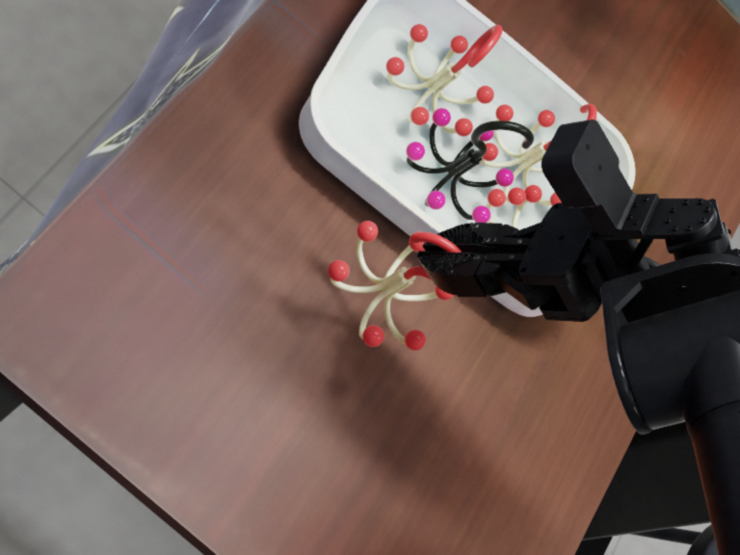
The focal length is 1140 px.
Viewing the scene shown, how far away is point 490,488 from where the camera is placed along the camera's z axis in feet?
3.748

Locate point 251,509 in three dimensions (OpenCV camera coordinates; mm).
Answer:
(-106, 206, 1016)

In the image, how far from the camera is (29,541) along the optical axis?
5.349 ft

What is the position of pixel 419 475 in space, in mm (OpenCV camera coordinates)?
(48, 192, 1108)

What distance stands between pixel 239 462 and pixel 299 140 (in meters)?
0.333

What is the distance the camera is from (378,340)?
1018 millimetres

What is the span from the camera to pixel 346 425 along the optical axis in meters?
1.085

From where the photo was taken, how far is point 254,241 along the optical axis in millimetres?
1094

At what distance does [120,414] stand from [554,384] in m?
0.472

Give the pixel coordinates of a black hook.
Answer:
(413, 152)

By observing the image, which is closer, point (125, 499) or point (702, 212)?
point (702, 212)

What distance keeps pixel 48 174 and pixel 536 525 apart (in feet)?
3.338

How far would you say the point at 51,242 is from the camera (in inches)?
39.29

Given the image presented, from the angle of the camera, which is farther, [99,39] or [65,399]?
[99,39]

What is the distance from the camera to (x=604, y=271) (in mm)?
864

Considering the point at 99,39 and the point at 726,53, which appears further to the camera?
the point at 99,39

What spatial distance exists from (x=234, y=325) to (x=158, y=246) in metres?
0.100

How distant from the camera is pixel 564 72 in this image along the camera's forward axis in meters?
1.356
